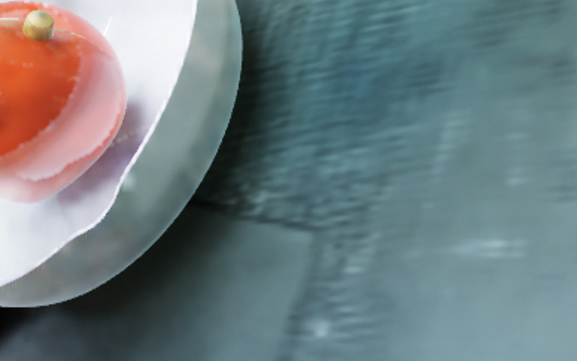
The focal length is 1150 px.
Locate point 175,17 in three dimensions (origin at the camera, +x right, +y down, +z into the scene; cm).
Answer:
(-3.3, -4.8, 33.4)

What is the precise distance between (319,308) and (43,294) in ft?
0.244

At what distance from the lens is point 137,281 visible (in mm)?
295

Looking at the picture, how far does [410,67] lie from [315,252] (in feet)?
0.156

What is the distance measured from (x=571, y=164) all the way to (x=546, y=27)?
0.114 feet

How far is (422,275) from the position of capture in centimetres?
23.6

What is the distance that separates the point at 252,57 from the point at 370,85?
4.6 cm

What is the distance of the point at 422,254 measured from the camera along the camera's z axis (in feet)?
0.782

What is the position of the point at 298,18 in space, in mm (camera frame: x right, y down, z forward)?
(3, -42, 301)

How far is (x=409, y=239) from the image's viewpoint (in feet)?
0.796

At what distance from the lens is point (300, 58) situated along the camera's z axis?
29.3 cm

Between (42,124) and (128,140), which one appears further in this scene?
(128,140)

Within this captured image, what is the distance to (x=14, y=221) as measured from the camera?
34.0 cm

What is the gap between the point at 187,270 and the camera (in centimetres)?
28.4

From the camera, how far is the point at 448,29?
0.263 meters
